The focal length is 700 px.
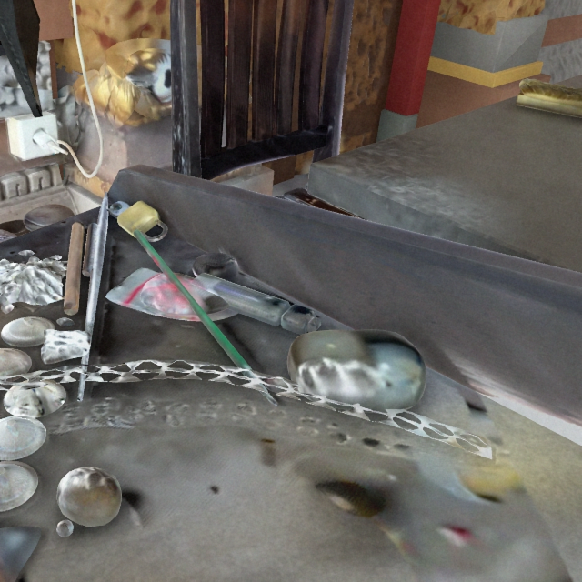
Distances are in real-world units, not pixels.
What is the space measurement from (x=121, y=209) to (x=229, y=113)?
907mm

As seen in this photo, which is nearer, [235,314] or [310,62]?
[235,314]

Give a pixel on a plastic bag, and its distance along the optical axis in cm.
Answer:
(157, 296), 41.9 cm

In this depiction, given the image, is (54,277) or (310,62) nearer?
(54,277)

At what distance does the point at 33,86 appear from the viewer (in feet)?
1.29

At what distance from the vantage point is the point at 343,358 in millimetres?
356

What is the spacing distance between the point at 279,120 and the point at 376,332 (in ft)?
3.89

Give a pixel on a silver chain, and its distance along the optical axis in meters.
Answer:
(35, 382), 0.339 meters

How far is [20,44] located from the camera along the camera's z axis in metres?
0.38

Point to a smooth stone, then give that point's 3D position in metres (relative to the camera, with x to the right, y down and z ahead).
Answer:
(376, 361), at (0.043, 0.036, 0.356)

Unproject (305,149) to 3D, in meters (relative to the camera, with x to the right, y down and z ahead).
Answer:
(0.032, -0.317, 1.577)

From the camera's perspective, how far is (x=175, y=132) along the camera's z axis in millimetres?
1313

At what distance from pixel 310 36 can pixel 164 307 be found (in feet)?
3.84

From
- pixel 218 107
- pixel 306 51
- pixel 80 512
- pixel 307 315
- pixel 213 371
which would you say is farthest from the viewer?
pixel 306 51

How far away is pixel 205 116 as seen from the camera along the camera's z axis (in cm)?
132.0

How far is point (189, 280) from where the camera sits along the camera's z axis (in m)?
0.43

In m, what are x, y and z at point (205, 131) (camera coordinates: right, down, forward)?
(-0.163, -0.302, 1.334)

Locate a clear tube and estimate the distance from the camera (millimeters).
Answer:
(264, 306), 414 millimeters

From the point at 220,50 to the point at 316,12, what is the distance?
0.27 m

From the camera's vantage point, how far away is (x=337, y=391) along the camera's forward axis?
1.146ft

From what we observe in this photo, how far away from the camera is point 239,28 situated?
1.30 meters

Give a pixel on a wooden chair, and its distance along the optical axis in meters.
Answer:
(218, 162), 1.391 meters
